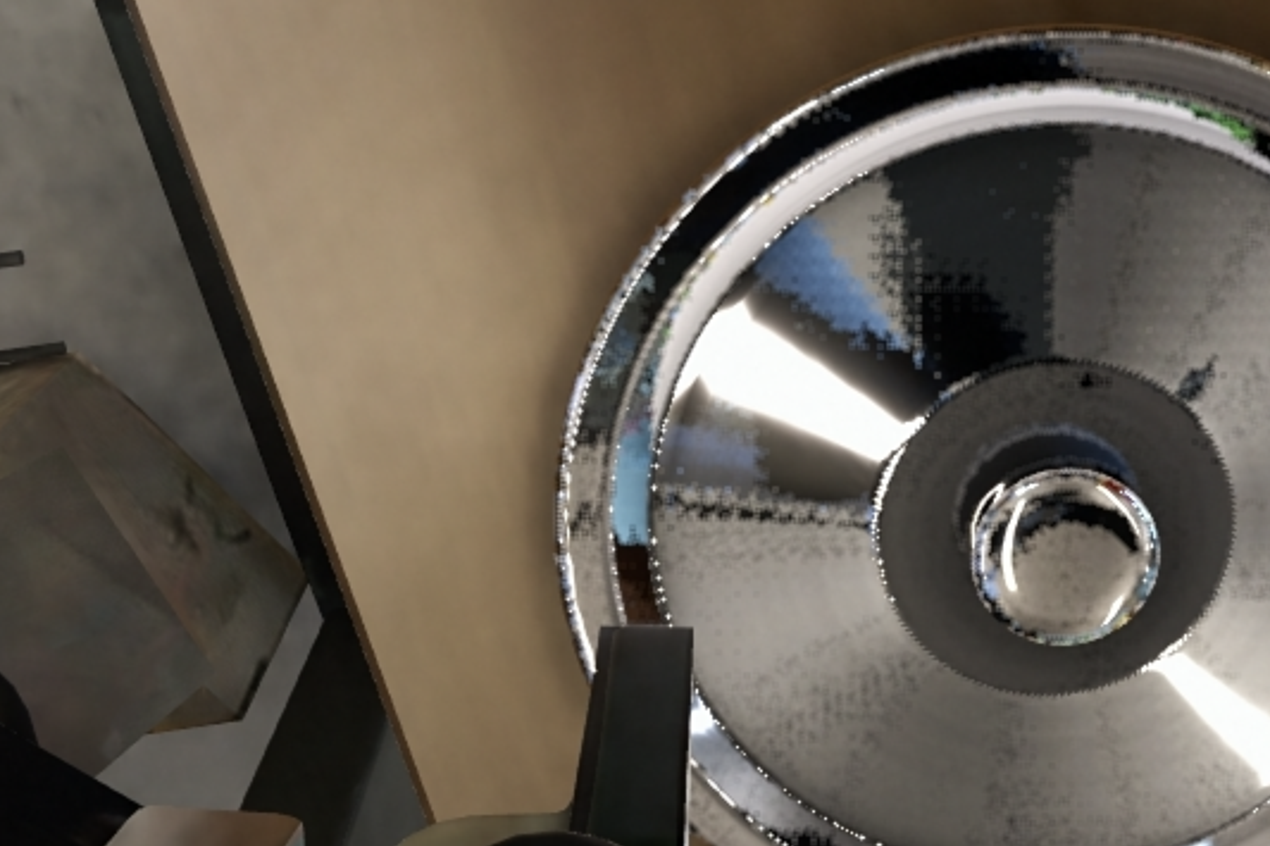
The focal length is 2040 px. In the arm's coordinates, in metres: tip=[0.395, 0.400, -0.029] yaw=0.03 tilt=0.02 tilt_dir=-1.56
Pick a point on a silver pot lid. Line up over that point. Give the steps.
Silver pot lid: at (1180, 413)
Spot straight below the gripper: (1028, 586)
Offset right in the image ≈ 0.015 m
Offset up in the image ≈ 0.015 m
Image right, in the arm's axes = (cos(yaw), sin(yaw)) = (cos(0.03), sin(0.03)) = (1.000, 0.030)
Image up, in the arm's axes = (-sin(yaw), cos(yaw)) = (-0.030, 1.000)
Move = offset right · image right + offset up · image up = 0.015 · (1.000, 0.030) + 0.015 · (-0.030, 1.000) = (0.015, 0.015) m
Goal = tip + move = (0.395, 0.400) + (0.015, 0.015) = (0.410, 0.415) m
Length of the move = √(0.015² + 0.015²) = 0.021 m
Lined up already (within 0.02 m)? 0.021 ≥ 0.02, so no
